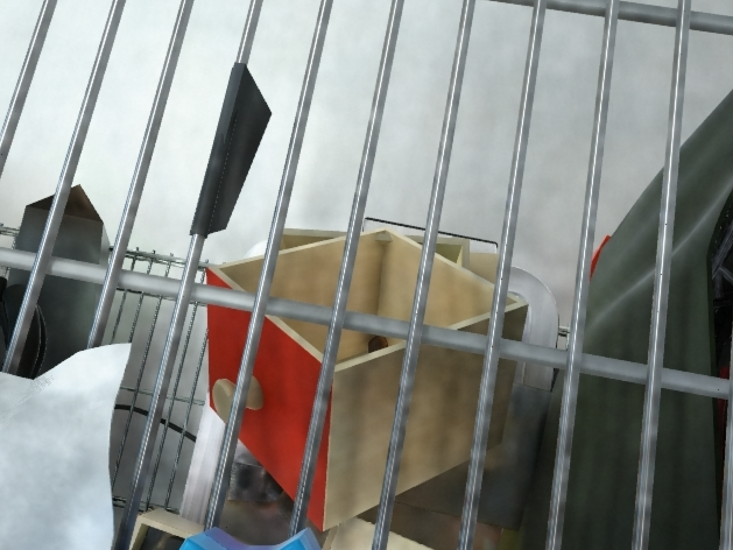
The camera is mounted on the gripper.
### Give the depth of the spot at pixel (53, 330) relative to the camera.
About 69.0 cm from the camera.

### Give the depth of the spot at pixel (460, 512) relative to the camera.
About 48.7 cm from the camera.

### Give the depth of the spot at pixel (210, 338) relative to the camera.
About 39.6 cm from the camera.

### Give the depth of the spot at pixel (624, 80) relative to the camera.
About 98.2 cm from the camera.

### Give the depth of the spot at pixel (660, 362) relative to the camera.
About 18.2 cm from the camera.

